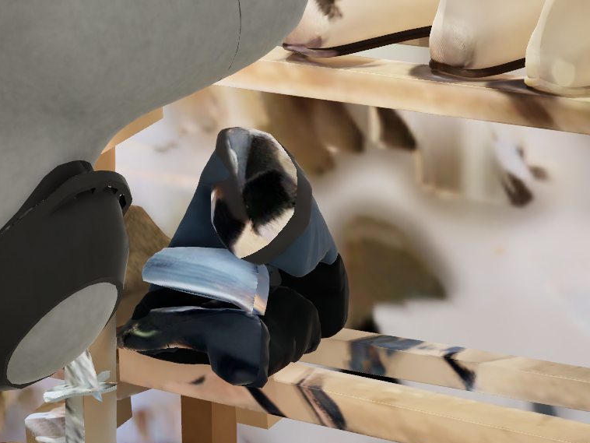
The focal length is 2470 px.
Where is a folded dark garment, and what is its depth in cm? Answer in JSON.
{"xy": [265, 205], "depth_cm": 179.1}
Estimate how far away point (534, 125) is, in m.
1.623
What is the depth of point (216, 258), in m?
1.827
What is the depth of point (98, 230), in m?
1.137
